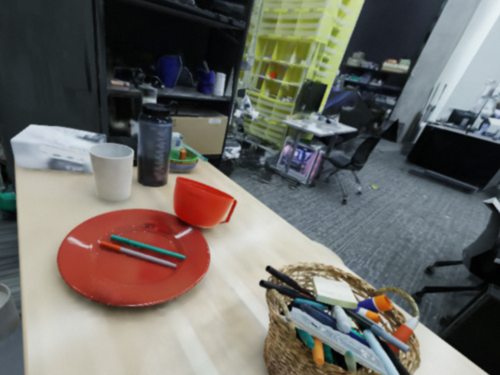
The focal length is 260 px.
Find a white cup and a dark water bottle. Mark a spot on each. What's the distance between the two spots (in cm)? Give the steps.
White cup: pixel (118, 159), depth: about 57.0 cm
Dark water bottle: pixel (156, 144), depth: about 67.1 cm
Gap in the image plane: about 8.6 cm
Depth gap = 67.1 - 57.0 = 10.1 cm
Distance = sqrt(gap in the image plane^2 + depth gap^2) = sqrt(8.6^2 + 10.1^2) = 13.3 cm
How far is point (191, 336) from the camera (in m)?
0.375
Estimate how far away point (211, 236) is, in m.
0.588
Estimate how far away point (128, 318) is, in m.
0.381
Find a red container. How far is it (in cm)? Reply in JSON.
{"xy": [210, 207], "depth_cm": 52.9}
